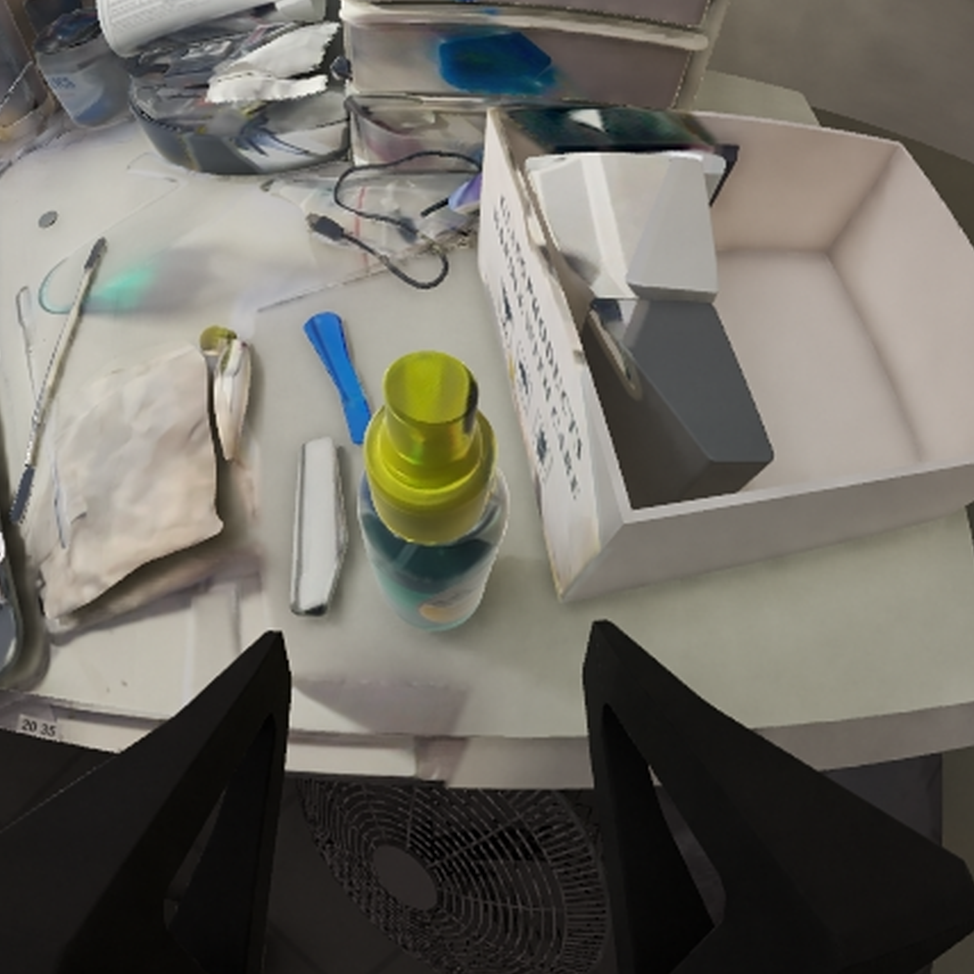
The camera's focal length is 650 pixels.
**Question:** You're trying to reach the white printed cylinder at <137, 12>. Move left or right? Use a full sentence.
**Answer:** To reach the white printed cylinder at <137, 12>, the hand has to go left.

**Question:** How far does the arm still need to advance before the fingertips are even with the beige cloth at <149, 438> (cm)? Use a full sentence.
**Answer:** The beige cloth at <149, 438> lies ahead of the gripper tips, along the gripper axis, by 16.0 centimeters.

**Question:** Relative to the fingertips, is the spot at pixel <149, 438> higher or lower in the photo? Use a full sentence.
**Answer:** The spot at pixel <149, 438> is higher in the photo.

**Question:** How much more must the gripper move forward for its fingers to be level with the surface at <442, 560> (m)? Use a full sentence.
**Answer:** In the gripper's forward direction, the gap from the tips to the surface at <442, 560> measures 0.052 meters.

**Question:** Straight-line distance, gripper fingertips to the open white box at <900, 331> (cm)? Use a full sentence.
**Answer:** The distance separating the open white box at <900, 331> from the fingertips is 31.7 centimeters.

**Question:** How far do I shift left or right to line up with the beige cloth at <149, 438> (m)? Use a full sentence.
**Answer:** Compared with the fingertips, the beige cloth at <149, 438> sits off to the side by 0.125 meters left.

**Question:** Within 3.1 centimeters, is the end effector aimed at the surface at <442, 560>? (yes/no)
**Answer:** Yes.

